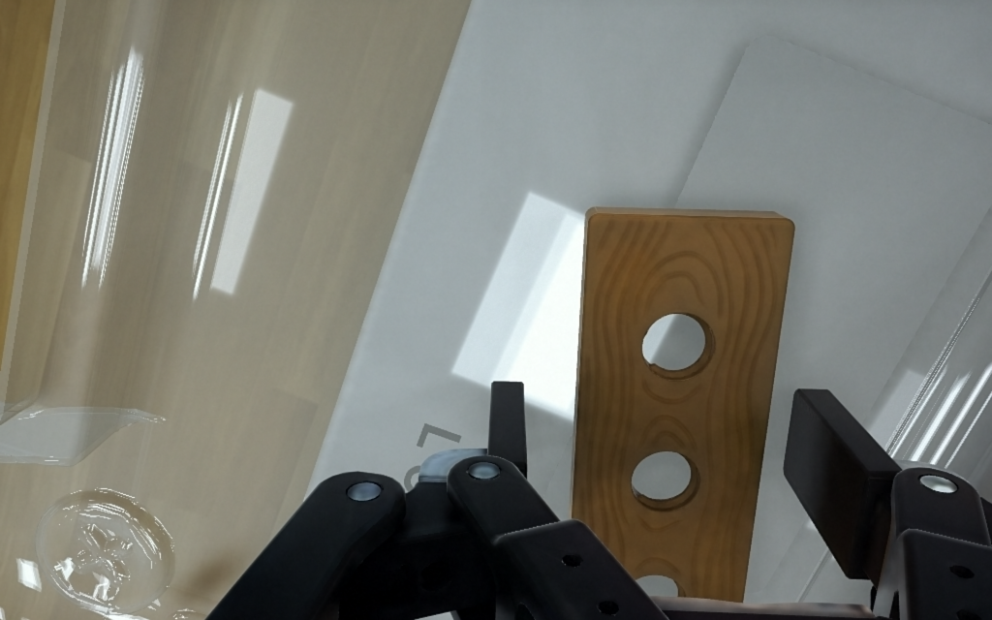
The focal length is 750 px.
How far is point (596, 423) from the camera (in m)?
0.155
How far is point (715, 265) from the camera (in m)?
0.144
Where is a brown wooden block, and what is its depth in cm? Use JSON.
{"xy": [669, 265], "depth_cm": 14.5}
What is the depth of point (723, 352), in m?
0.150
